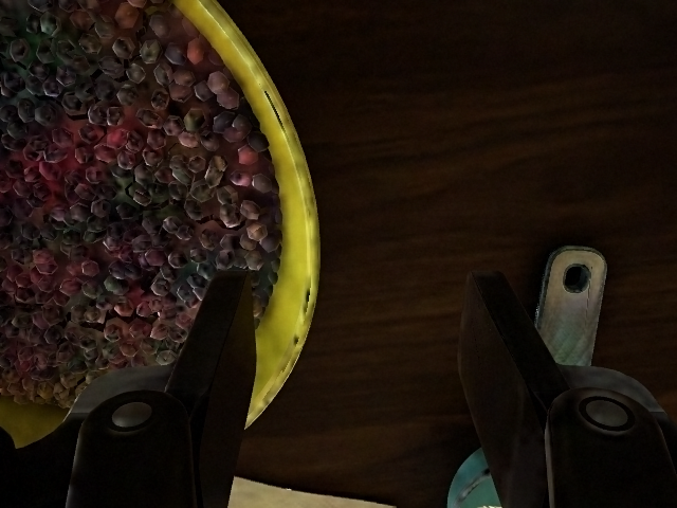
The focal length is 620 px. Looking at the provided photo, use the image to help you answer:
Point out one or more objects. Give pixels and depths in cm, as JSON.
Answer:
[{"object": "small teal measuring cup", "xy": [571, 324], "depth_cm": 22.6}]

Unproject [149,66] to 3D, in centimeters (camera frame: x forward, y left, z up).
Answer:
(15.5, 4.7, 4.7)

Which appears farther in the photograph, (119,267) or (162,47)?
(119,267)

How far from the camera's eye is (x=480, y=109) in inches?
8.05

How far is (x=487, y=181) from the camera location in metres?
0.22

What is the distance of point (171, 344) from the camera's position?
0.19m

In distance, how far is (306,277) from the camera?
159mm

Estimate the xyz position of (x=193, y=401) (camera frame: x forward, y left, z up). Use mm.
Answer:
(79, 18, -19)

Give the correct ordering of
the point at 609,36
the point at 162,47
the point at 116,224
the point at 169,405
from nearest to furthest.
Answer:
the point at 169,405 → the point at 162,47 → the point at 116,224 → the point at 609,36

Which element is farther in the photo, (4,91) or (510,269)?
(510,269)

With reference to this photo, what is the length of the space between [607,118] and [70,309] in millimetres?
182

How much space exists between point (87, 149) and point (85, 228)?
0.086 feet

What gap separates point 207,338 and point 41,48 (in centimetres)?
10.5

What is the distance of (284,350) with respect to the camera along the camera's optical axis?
0.561 ft

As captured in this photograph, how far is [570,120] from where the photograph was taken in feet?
0.68

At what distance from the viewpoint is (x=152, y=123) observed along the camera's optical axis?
15.5cm

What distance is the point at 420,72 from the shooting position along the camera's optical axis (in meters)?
0.20
